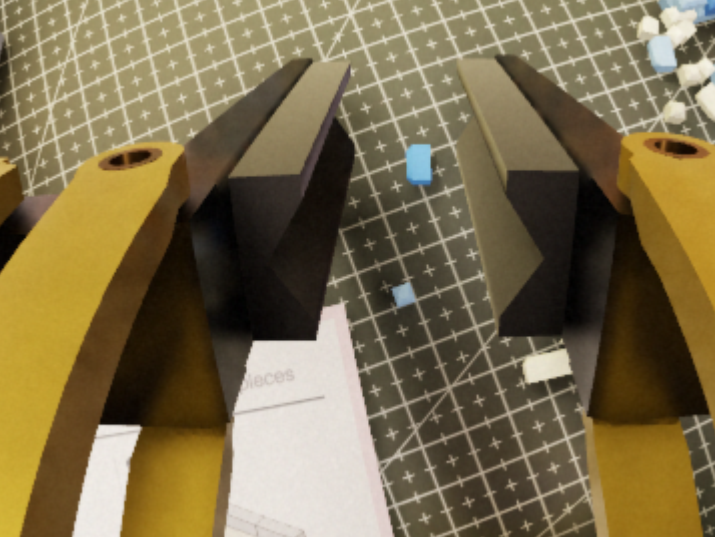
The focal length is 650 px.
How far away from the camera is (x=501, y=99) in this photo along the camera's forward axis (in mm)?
91

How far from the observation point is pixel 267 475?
0.444ft

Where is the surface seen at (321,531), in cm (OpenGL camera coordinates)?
(-0.8, -5.6, -13.3)

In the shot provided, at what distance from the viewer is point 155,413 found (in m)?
0.063

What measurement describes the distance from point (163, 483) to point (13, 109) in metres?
0.138

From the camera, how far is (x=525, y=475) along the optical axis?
13.3cm

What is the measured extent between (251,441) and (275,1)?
10.4cm

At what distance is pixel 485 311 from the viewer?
0.138 m

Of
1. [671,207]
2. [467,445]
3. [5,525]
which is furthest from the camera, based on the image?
[467,445]

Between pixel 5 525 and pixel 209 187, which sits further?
pixel 209 187

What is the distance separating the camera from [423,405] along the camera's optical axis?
137 millimetres

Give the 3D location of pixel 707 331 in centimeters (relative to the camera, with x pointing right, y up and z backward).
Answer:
(1.8, -0.3, -3.0)

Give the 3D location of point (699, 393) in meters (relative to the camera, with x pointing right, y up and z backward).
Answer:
(0.034, -0.012, -0.058)

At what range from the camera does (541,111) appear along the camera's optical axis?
0.268 feet

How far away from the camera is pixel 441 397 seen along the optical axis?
0.137m

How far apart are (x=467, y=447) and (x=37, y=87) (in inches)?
5.53

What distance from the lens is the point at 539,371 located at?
132 millimetres

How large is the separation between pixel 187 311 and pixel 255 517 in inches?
3.64

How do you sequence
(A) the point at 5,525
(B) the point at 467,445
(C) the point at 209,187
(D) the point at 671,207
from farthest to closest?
1. (B) the point at 467,445
2. (C) the point at 209,187
3. (D) the point at 671,207
4. (A) the point at 5,525

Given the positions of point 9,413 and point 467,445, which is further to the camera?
point 467,445

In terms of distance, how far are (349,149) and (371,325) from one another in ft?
0.125

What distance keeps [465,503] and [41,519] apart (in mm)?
124
